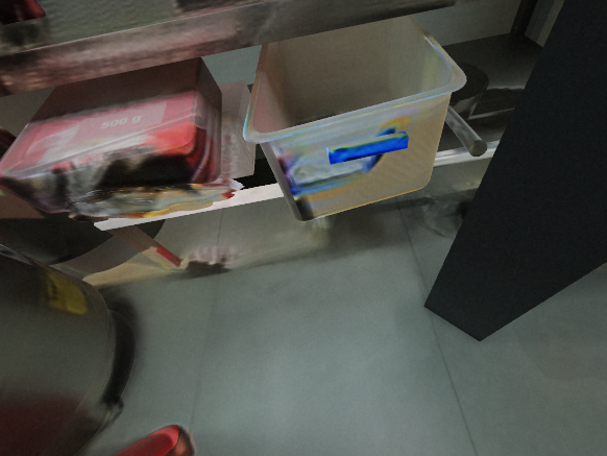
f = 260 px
Question: If you measured straight from the red plastic box at column 95, row 190 to the spot at column 193, row 117 with a ruler, what would you get? I need it in inches.
Answer: Estimated: 7 in.

Question: If you measured straight from the spot at column 530, row 262 to the spot at column 348, row 129 with a ruler, what would you get? I need it in inches.
Answer: Estimated: 12 in.

Question: If you measured straight from the spot at column 396, row 95 to the spot at column 544, row 61 with a ruler, what would you get? I need it in inches.
Answer: Estimated: 18 in.

